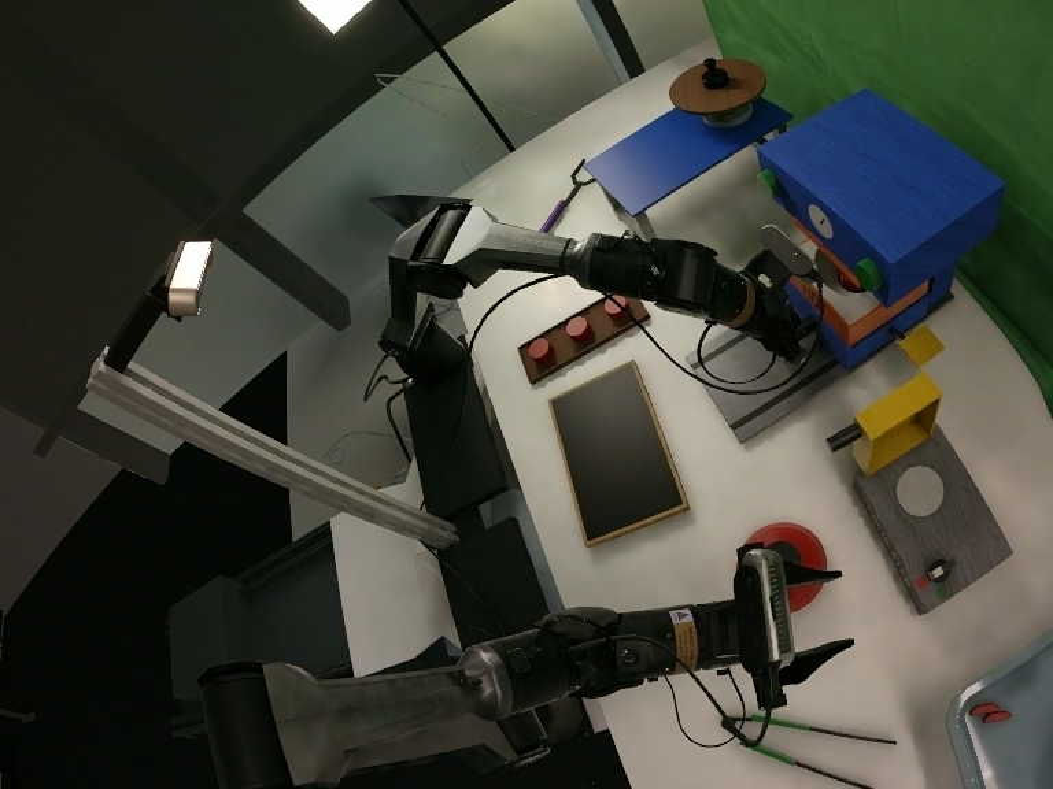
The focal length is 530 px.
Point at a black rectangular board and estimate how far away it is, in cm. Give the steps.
Position in the image: (614, 496)
Edges: (566, 470), (663, 435)
Apparent size = √((663 − 566)² + (470 − 435)²) = 103 px
Physical size ≈ 13.9 cm
Distance = focal length × physical size / apparent size = 530 × 13.9 / 103 = 71.5 cm
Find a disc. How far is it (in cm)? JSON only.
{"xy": [715, 102], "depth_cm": 66.4}
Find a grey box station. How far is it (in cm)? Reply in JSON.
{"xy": [939, 545], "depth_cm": 41.8}
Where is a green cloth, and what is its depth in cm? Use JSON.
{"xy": [1045, 381], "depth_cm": 43.3}
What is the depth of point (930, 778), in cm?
33.7
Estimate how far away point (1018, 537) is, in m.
0.40
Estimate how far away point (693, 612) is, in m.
0.38
